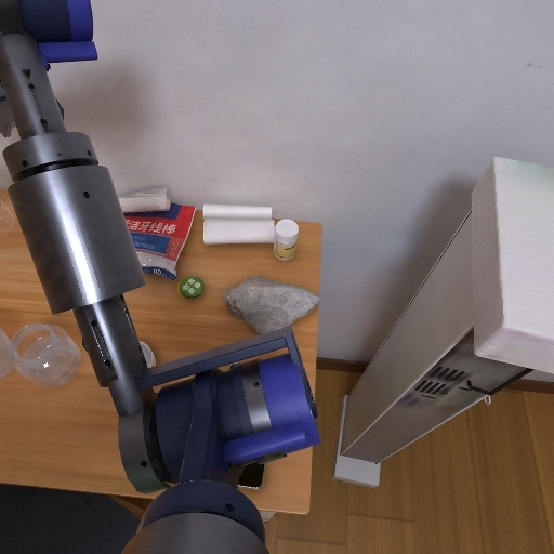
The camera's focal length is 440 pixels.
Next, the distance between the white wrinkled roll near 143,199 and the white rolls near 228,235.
6.5 inches
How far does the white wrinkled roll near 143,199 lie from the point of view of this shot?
30.2 inches
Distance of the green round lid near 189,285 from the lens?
28.2 inches
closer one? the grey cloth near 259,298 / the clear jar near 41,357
The clear jar
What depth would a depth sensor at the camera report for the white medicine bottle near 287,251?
29.2 inches
